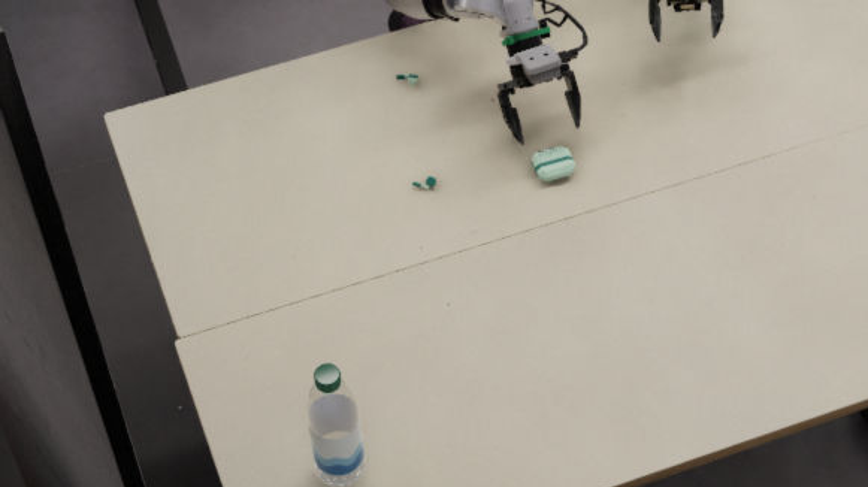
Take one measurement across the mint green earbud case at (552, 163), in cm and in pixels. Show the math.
Actual size ≈ 5.3 cm
Endpoints: (534, 169), (571, 158)
Apparent size = √((571 - 534)² + (169 - 158)²) = 39 px
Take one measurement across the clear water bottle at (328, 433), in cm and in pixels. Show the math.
Actual size ≈ 6.0 cm
Endpoints: (310, 436), (361, 429)
Apparent size = √((361 - 310)² + (436 - 429)²) = 51 px
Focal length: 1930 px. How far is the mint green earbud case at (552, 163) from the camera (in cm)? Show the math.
Distance from the camera = focal length · actual size / apparent size = 1930 · 5.3 / 39 = 262.3 cm
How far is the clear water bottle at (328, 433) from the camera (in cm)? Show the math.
Distance from the camera = focal length · actual size / apparent size = 1930 · 6.0 / 51 = 227.1 cm
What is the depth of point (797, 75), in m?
2.736
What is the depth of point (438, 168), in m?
2.648
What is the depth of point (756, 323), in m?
2.497
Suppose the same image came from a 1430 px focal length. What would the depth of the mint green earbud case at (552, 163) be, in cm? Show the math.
Distance from the camera = focal length · actual size / apparent size = 1430 · 5.3 / 39 = 194.3 cm
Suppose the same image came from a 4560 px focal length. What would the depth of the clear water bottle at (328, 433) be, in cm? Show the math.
Distance from the camera = focal length · actual size / apparent size = 4560 · 6.0 / 51 = 536.5 cm
